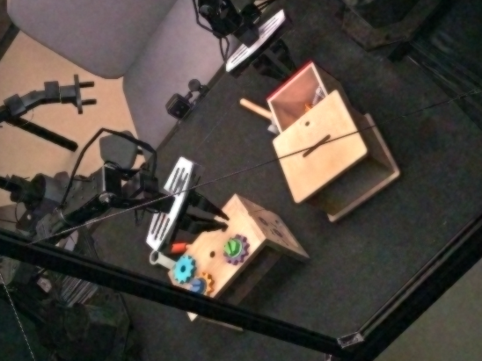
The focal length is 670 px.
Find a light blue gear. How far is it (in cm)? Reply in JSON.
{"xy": [188, 266], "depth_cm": 122.2}
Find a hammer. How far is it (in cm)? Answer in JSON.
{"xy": [266, 114], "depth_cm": 138.0}
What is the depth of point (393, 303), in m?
1.04
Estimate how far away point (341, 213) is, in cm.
116.8
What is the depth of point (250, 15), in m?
1.27
